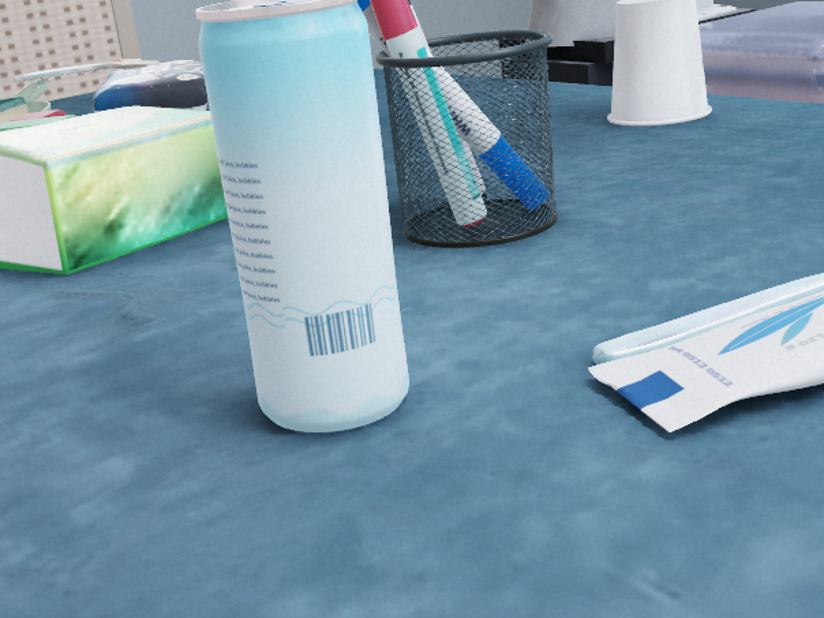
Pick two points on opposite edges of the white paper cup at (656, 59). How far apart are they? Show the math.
Physical size ≈ 5.9 cm
Edge pixels: (613, 64), (701, 54)
Size in pixels = √((701 - 613)² + (64 - 54)²) = 89 px
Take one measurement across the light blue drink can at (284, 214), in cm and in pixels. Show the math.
Physical size ≈ 5.3 cm
Edge pixels: (229, 222), (387, 202)
Size in pixels = √((387 - 229)² + (222 - 202)²) = 159 px
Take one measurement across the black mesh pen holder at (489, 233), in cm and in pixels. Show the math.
Physical size ≈ 8.1 cm
Edge pixels: (393, 149), (550, 131)
Size in pixels = √((550 - 393)² + (149 - 131)²) = 158 px
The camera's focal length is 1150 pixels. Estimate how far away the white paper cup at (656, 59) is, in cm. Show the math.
Distance from the camera = focal length · physical size / size in pixels = 1150 · 5.9 / 89 = 76.2 cm
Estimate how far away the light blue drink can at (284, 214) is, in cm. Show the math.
Distance from the camera = focal length · physical size / size in pixels = 1150 · 5.3 / 159 = 38.3 cm
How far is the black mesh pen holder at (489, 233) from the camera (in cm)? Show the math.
Distance from the camera = focal length · physical size / size in pixels = 1150 · 8.1 / 158 = 59.0 cm
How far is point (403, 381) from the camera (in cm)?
40.8
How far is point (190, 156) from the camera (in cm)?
66.9
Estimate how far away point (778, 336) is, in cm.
38.7
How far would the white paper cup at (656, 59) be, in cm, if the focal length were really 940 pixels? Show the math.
Distance from the camera = focal length · physical size / size in pixels = 940 · 5.9 / 89 = 62.3 cm
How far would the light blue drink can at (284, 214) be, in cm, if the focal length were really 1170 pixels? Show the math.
Distance from the camera = focal length · physical size / size in pixels = 1170 · 5.3 / 159 = 39.0 cm
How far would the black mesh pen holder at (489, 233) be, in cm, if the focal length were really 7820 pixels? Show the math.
Distance from the camera = focal length · physical size / size in pixels = 7820 · 8.1 / 158 = 400.9 cm
